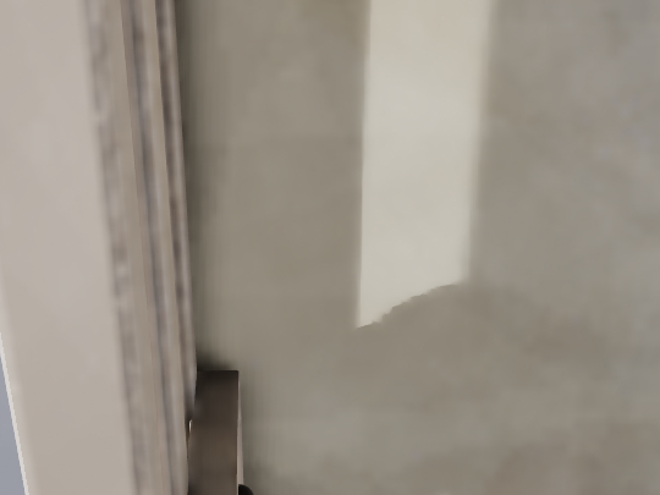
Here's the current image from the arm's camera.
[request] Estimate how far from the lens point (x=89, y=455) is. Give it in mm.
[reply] Its depth is about 70 millimetres.
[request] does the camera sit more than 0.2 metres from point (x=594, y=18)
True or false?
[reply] False.
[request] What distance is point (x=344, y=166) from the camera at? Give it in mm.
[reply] About 114 millimetres.
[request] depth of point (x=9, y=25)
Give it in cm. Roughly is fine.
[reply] That's 5 centimetres.
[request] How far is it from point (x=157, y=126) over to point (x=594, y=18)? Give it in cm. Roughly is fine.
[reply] Somewhere around 5 centimetres.
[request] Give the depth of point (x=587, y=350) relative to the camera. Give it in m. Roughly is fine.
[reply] Roughly 0.13 metres.
